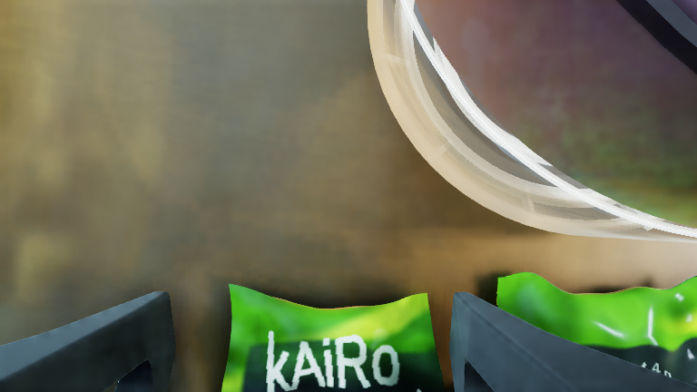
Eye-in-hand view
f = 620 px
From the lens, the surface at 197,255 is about 13.2 cm away.
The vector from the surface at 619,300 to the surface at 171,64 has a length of 10.6 cm.
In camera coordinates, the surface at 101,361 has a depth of 8.9 cm.
